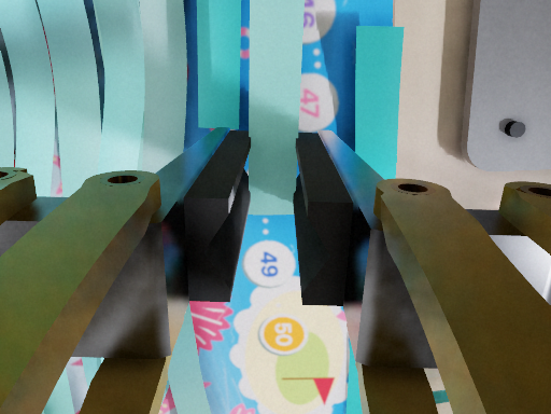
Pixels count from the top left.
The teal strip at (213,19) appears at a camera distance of 141mm.
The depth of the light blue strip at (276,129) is 119mm.
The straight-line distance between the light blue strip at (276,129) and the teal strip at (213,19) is 52mm.
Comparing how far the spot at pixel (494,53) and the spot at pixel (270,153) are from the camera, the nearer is the spot at pixel (270,153).
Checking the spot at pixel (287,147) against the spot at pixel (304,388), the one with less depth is the spot at pixel (287,147).
